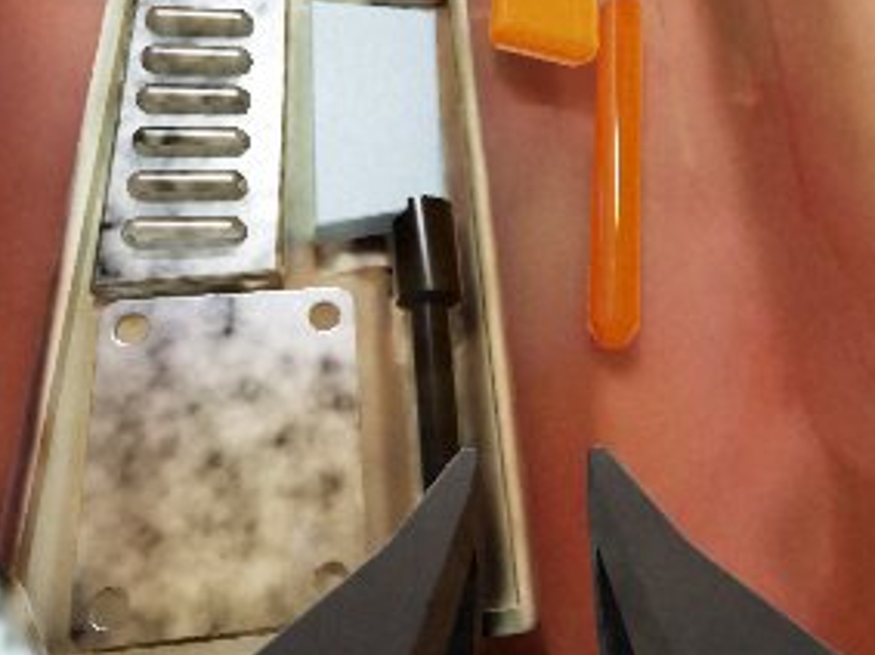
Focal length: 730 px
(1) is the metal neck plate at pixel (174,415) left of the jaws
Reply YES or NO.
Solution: YES.
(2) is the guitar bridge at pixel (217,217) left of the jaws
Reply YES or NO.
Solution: YES.
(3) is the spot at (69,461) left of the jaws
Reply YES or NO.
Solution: YES.
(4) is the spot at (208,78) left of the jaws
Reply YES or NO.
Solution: YES.
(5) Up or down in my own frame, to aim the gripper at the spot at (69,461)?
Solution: The gripper should go down.
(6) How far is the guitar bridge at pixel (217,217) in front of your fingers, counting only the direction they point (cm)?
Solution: 5.0cm in the pointing direction.
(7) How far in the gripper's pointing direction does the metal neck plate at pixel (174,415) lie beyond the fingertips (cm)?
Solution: 2.4cm along the approach axis.
